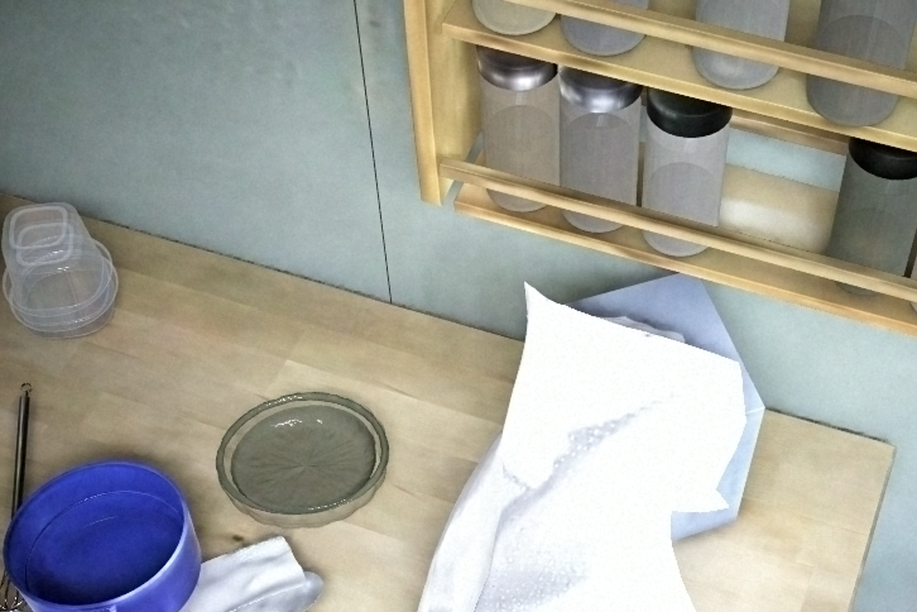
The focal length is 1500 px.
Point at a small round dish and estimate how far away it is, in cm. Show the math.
Position in the image: (294, 464)
Edges: (216, 459), (388, 459)
Span in pixels = 388 − 216 = 172 px
Physical span ≈ 11.0 cm
Depth = focal length × physical span / span in pixels = 1500 × 11.0 / 172 = 95.9 cm
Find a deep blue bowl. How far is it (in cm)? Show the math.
Position in the image: (102, 544)
Edges: (34, 493), (179, 610)
Span in pixels = √((179 − 34)² + (610 − 493)²) = 186 px
Physical span ≈ 11.5 cm
Depth = focal length × physical span / span in pixels = 1500 × 11.5 / 186 = 92.7 cm
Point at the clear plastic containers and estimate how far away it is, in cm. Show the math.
Position in the image: (43, 275)
Edges: (55, 202), (58, 323)
Span in pixels = √((58 − 55)² + (323 − 202)²) = 121 px
Physical span ≈ 8.2 cm
Depth = focal length × physical span / span in pixels = 1500 × 8.2 / 121 = 101.7 cm
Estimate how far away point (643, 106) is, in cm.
84.5
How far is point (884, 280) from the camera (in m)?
0.74
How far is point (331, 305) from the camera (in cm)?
105.5
